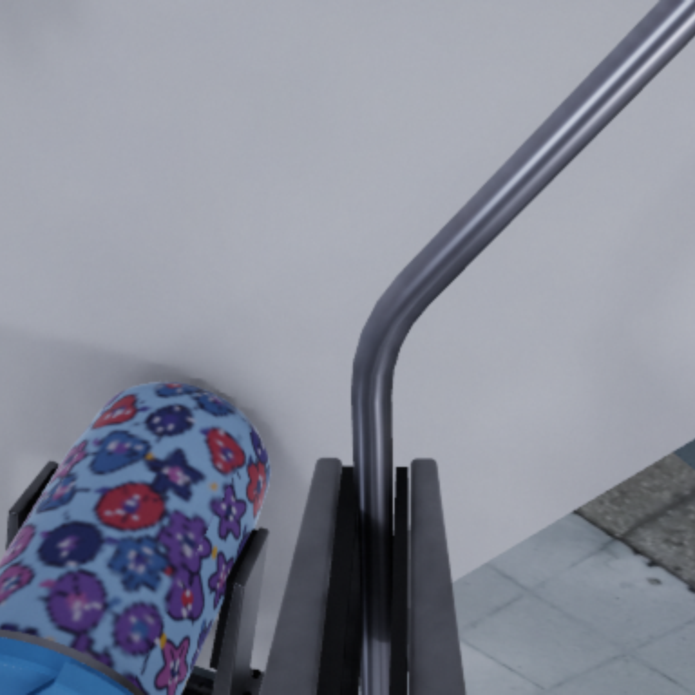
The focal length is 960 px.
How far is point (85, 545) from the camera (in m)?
0.310
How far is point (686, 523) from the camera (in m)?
1.880
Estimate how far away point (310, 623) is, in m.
0.122
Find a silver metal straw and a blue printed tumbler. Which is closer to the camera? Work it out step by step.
Silver metal straw: pixel (523, 181), depth: about 12.1 cm
Blue printed tumbler: pixel (73, 578), depth: about 30.1 cm
Compare the depths: 12.1 < 30.1
Answer: silver metal straw
